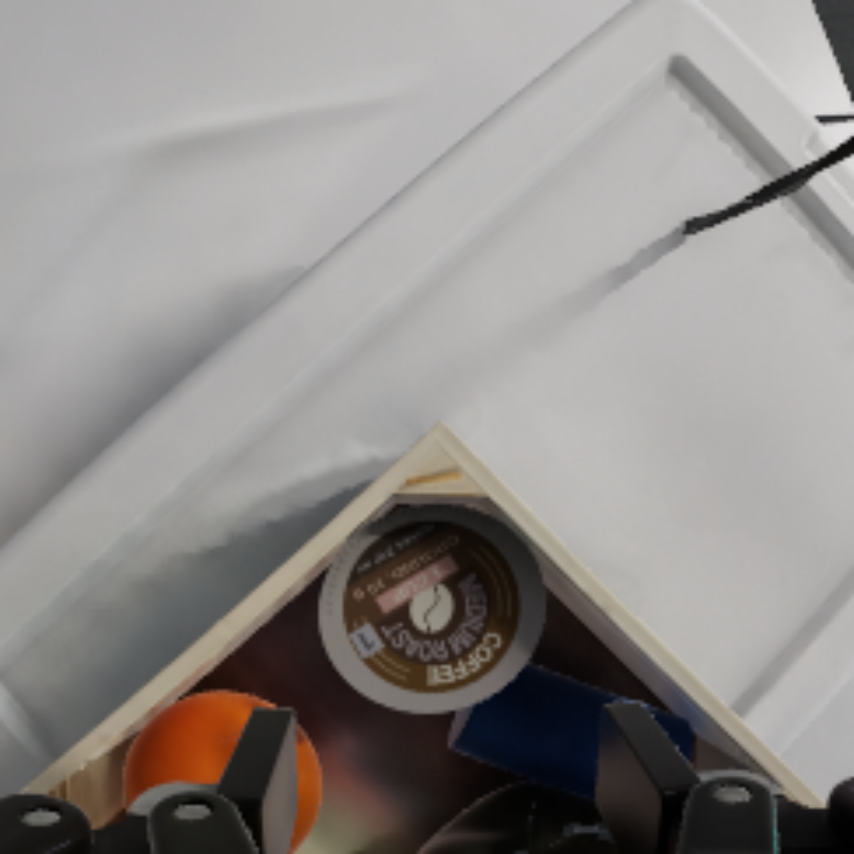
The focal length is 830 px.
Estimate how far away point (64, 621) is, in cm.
21.4
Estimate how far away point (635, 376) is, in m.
0.233
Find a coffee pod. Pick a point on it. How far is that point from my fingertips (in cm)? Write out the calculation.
Where the fingertips would meet: at (445, 752), depth ≈ 13.5 cm
Coffee pod: at (421, 596), depth ≈ 17.4 cm
Ahead = object depth - fingertip depth = 17.4 - 13.5 = 3.9 cm
Right of the fingertips ≈ -0.3 cm
Down from the fingertips ≈ -1.7 cm
Total distance = sqrt(ahead^2 + right^2 + down^2) = sqrt(3.9^2 + (-0.3)^2 + (-1.7)^2) = 4.3 cm
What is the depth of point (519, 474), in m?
0.227
